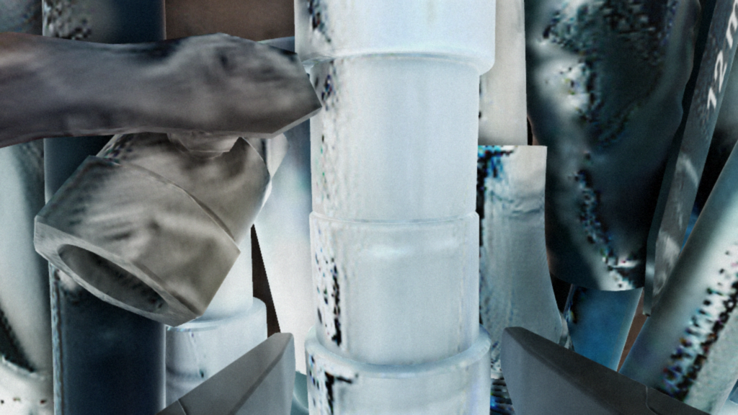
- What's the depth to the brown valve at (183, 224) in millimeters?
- 73 mm
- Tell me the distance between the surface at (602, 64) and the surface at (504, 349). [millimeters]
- 68 mm
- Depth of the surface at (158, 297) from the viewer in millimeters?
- 88 mm
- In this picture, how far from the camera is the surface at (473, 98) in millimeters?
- 88 mm
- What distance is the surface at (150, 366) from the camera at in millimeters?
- 101 mm
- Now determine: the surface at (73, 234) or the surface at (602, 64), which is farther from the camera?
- the surface at (602, 64)
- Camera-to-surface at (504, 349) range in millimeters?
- 103 mm
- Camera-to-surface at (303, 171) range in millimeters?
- 109 mm
